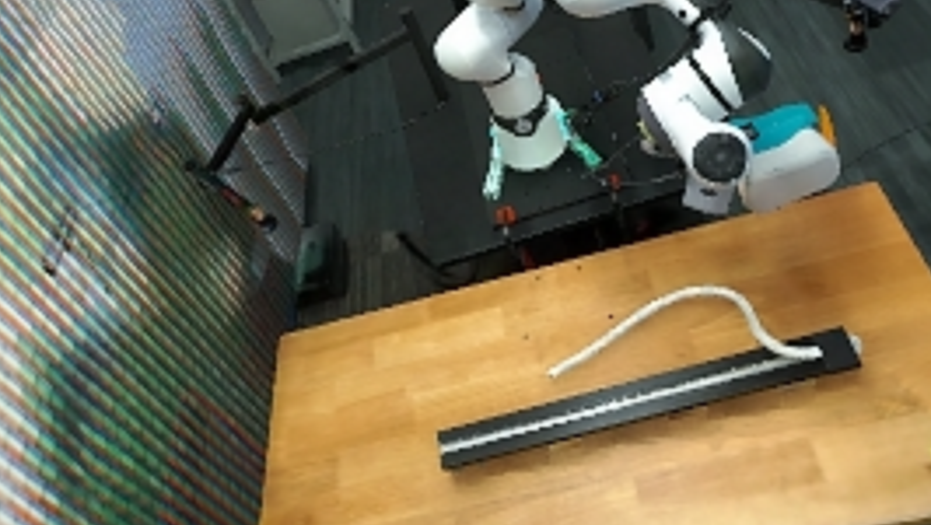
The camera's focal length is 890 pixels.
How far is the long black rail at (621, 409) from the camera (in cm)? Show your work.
True size ≈ 67.6 cm
Opposite edges: (441, 456), (860, 347)
Size in pixels = √((860 − 441)² + (456 − 347)²) = 433 px
Distance from the camera = focal length × true size ÷ size in pixels = 890 × 67.6 ÷ 433 = 138.9 cm
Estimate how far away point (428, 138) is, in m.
2.164
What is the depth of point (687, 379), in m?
1.407
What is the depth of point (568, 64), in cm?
214.7
